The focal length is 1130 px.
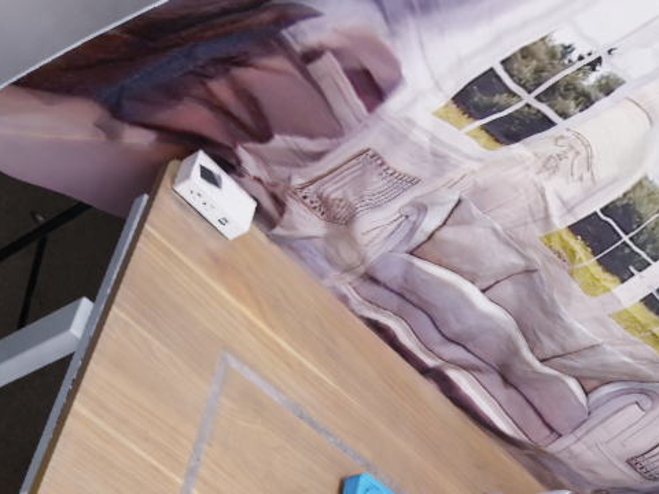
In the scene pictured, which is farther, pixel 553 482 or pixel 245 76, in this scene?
pixel 553 482

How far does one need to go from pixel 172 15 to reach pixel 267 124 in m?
0.256

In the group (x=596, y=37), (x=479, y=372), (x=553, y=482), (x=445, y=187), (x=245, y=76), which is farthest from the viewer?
(x=553, y=482)

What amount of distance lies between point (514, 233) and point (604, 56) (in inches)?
16.06

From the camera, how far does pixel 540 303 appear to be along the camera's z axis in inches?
79.11

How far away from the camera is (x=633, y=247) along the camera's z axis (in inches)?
71.78

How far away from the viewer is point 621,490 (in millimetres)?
2343

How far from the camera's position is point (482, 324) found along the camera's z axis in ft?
6.929

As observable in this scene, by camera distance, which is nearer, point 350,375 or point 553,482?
point 350,375

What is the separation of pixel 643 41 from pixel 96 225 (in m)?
1.691

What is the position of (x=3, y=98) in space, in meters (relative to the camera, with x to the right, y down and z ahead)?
(-0.510, -0.233, 1.758)

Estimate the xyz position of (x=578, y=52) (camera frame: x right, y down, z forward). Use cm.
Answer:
(34.8, -27.1, 157.7)

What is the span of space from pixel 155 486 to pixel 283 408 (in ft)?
1.068

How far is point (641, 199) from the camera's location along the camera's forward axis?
1.756 meters

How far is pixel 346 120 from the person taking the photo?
1713 millimetres

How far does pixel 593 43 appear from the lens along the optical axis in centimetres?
156.4

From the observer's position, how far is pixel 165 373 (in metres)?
1.668
